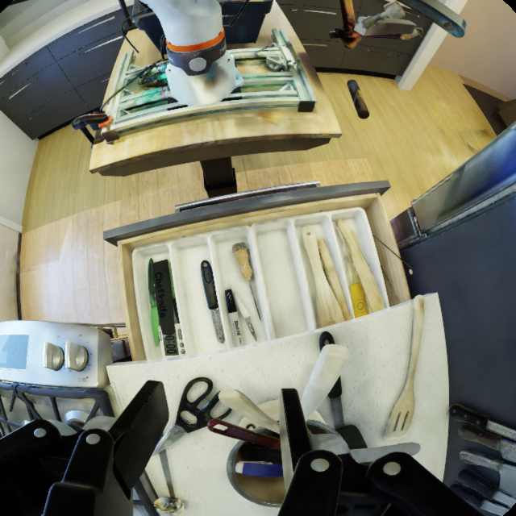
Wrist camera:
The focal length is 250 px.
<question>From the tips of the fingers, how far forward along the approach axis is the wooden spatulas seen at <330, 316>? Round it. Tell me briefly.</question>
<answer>The wooden spatulas seen at <330, 316> is 16 inches ahead.</answer>
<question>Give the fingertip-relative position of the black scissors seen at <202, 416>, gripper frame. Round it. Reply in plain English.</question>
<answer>To get to the black scissors seen at <202, 416>: 3 inches to the left, 8 inches down and 10 inches forward.</answer>
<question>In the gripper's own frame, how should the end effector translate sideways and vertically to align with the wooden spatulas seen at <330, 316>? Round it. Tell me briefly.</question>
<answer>It's 7 inches to the right and 3 inches down.</answer>
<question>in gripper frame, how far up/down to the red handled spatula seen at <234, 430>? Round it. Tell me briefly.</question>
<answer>Move the gripper 6 inches down.</answer>
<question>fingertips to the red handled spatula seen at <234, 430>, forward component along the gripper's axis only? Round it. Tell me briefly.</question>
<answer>Looks like 6 inches.</answer>
